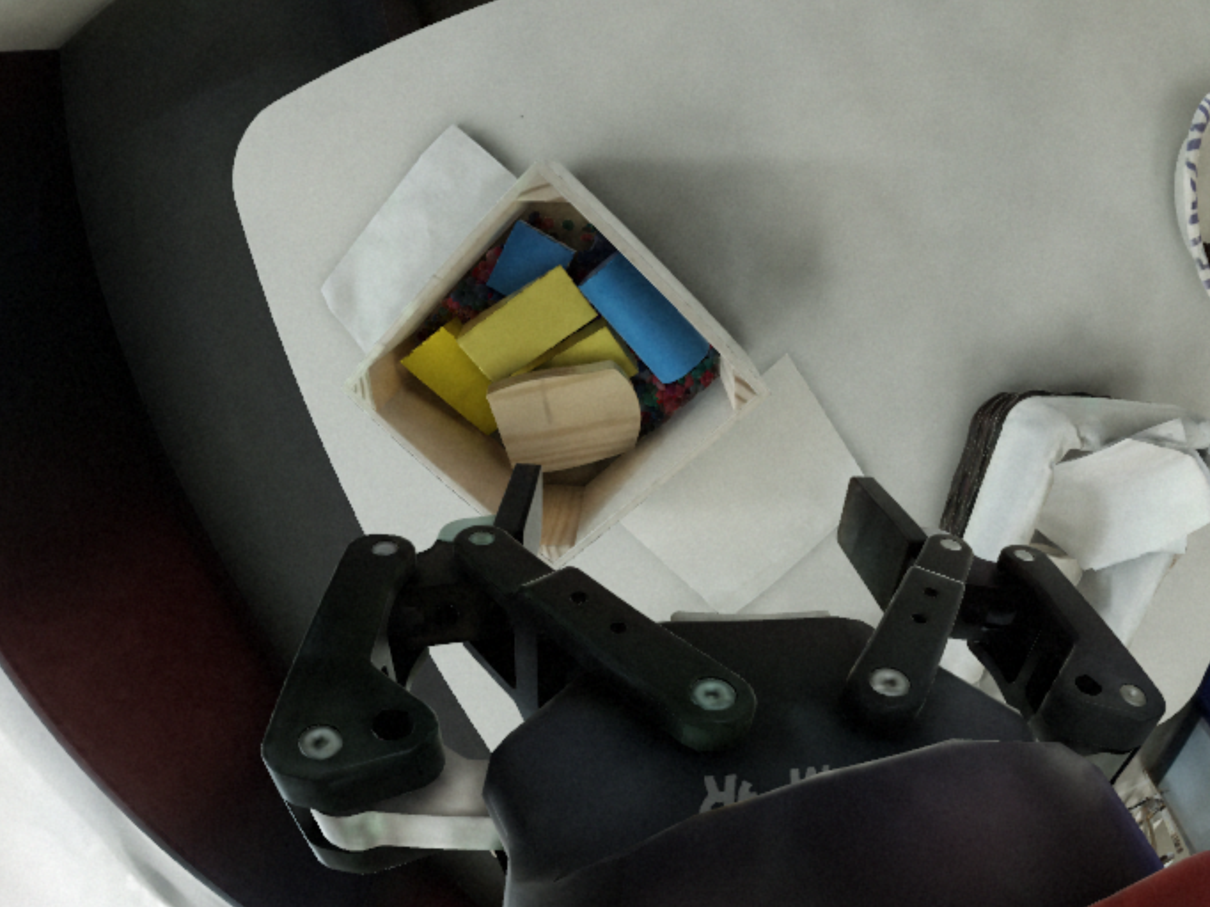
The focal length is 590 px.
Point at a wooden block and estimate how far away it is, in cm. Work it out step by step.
Location: (557, 416)
Opposite edges: (500, 432), (636, 398)
Span in pixels = sqrt((636 - 500)^2 + (432 - 398)^2) = 140 px
Physical span ≈ 6.8 cm
Distance from the camera = focal length * physical span / span in pixels = 590 * 6.8 / 140 = 28.7 cm
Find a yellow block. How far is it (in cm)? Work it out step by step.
Location: (529, 332)
Opposite edges: (472, 360), (577, 287)
Span in pixels = sqrt((577 - 472)^2 + (360 - 287)^2) = 128 px
Physical span ≈ 5.9 cm
Distance from the camera = focal length * physical span / span in pixels = 590 * 5.9 / 128 = 27.2 cm
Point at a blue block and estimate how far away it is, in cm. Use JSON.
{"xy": [511, 274], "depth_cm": 26.1}
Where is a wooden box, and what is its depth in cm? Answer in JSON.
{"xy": [593, 487], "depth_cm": 30.9}
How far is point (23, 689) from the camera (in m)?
0.389
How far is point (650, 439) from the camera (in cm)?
29.6
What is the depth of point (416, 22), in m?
0.814
